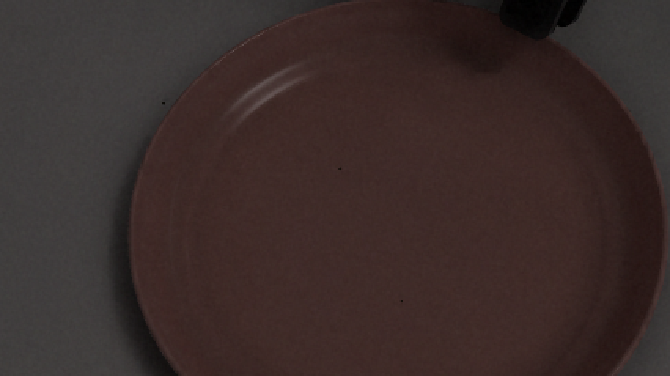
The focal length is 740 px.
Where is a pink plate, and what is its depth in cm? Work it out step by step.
Position in the image: (497, 268)
Edges: (127, 235), (668, 235)
Size in the image = 668 - 127 = 541 px
Actual size ~ 20.2 cm
Distance from the camera = focal length * actual size / size in the image = 740 * 20.2 / 541 = 27.6 cm
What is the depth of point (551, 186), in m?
0.299
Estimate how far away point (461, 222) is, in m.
0.295
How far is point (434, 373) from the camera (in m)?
0.270
